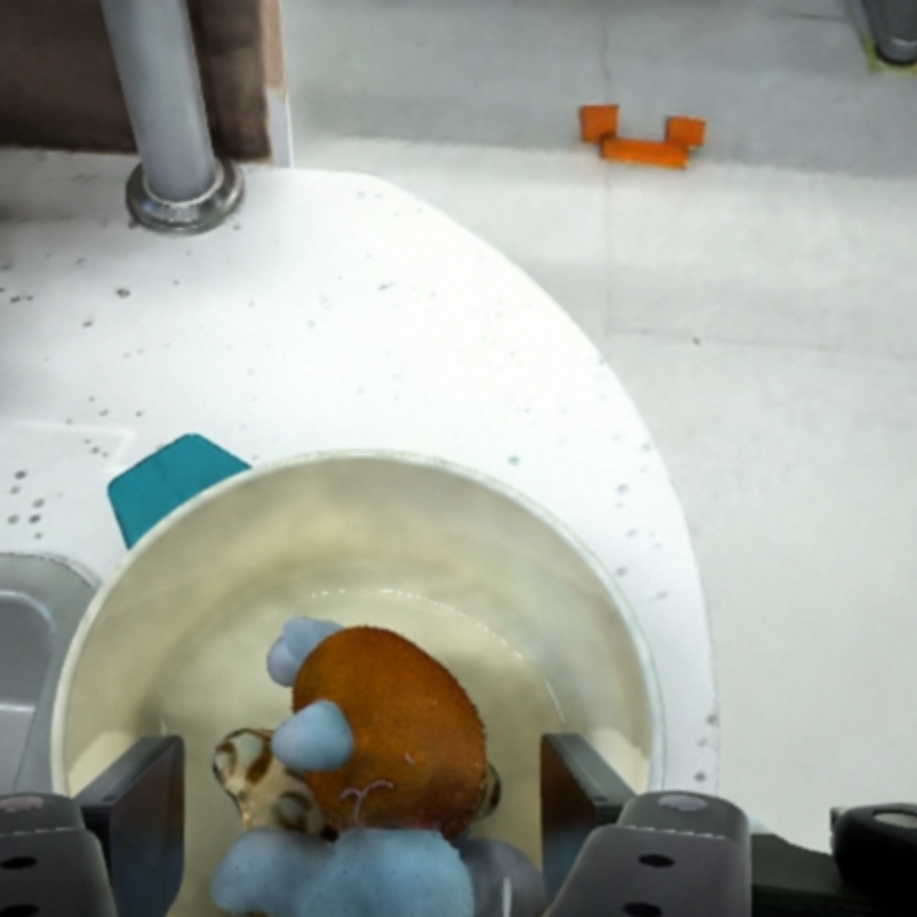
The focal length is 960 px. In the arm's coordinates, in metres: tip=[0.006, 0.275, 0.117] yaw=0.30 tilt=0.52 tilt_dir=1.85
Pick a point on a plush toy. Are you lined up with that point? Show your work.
Plush toy: at (400, 847)
Going straight down, the gripper lands at: (364, 856)
Offset right in the picture ~ 0.007 m
Offset up in the picture ~ 0.001 m
Picture right, in the arm's axes = (cos(yaw), sin(yaw)) = (cos(0.30), sin(0.30)) = (0.955, 0.296)
Picture up, in the arm's axes = (-sin(yaw), cos(yaw)) = (-0.296, 0.955)
Move = offset right * picture right + offset up * picture up = 0.007 * (0.955, 0.296) + 0.001 * (-0.296, 0.955) = (0.006, 0.003) m
New position = tip + move = (0.006, 0.275) + (0.006, 0.003) = (0.012, 0.278) m
Length of the move = sqrt(0.006**2 + 0.003**2) = 0.007 m
Lined up (within 0.02 m)? 0.007 < 0.02, so yes
